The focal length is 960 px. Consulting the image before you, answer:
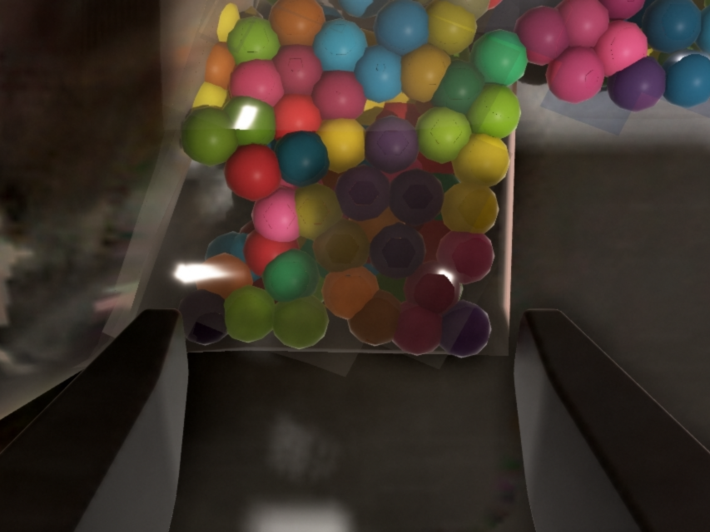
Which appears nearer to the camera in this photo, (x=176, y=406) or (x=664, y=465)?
(x=664, y=465)

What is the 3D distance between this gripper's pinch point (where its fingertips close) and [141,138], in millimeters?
35

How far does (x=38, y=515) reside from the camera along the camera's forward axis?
0.248 feet

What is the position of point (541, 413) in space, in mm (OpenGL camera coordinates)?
(19, -15, -99)

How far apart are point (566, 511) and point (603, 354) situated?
16 millimetres

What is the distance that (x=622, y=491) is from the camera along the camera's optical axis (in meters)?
0.080

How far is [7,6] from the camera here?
3.90 inches

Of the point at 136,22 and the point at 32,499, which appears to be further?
the point at 136,22

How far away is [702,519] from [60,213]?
7.1 centimetres

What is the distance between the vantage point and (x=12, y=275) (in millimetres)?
104

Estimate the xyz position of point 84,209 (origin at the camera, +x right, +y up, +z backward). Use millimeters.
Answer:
(-31, 6, -109)

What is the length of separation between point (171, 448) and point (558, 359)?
0.042m

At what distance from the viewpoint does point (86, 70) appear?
0.103 metres

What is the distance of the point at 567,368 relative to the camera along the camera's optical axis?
0.316ft

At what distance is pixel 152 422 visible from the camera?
3.70 inches

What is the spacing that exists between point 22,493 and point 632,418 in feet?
0.176

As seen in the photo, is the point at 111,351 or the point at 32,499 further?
the point at 111,351

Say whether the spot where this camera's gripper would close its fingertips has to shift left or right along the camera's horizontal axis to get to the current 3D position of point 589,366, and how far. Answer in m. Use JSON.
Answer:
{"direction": "right", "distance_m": 0.024}

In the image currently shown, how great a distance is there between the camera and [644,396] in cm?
9.2

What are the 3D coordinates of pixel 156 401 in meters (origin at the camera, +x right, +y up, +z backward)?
(-0.020, -0.013, -0.095)

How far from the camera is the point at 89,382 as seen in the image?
0.093 metres

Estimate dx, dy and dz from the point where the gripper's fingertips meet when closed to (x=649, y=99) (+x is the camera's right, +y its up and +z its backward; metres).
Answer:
(0.039, 0.031, -0.014)
